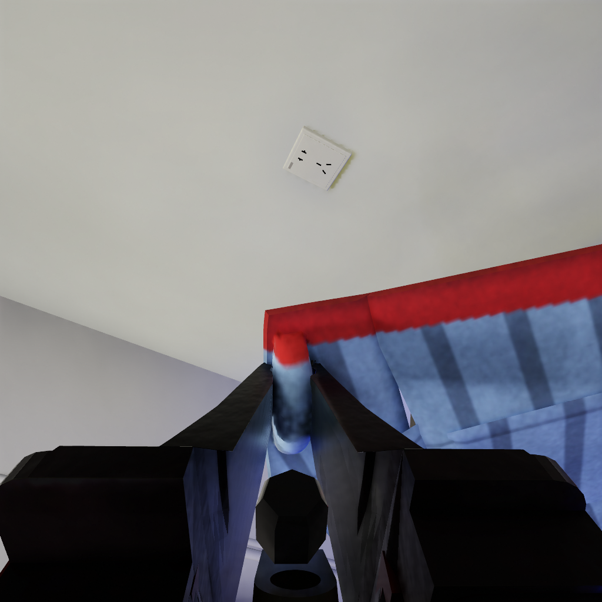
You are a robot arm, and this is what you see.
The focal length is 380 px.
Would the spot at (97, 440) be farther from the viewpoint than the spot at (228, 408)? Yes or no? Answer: yes
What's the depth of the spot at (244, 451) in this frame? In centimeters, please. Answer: About 9 cm from the camera.
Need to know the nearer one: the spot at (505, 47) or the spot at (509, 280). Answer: the spot at (509, 280)
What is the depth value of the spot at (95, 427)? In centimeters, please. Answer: That's 132 cm.
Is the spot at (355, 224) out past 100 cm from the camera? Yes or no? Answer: no
